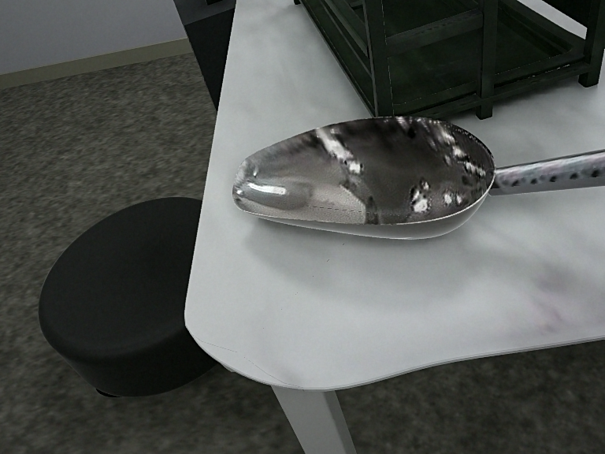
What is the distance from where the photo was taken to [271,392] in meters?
1.089

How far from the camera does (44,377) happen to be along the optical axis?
1243mm

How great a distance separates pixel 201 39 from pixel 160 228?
56.7cm

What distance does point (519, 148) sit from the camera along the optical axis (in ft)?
1.285

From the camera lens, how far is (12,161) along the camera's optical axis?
2003mm

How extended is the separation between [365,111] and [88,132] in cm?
181.1

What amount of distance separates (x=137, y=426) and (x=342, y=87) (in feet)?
2.916

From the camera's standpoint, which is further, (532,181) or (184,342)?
(184,342)

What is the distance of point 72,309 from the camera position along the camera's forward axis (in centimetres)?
107.3

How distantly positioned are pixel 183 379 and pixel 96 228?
428mm

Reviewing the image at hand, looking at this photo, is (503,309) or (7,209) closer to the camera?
(503,309)

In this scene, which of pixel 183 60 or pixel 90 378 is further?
pixel 183 60

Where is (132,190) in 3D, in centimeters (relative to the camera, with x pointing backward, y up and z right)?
(-170.0, 11.7, -54.0)

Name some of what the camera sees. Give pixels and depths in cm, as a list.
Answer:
- silver metal scoop (328, 170): 40.3 cm

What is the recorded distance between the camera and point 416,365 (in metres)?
0.287

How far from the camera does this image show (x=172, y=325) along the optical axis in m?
0.989

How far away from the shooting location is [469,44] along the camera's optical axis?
48.9cm

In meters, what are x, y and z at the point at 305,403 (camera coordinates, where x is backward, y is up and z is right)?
(-0.448, -0.148, 0.002)
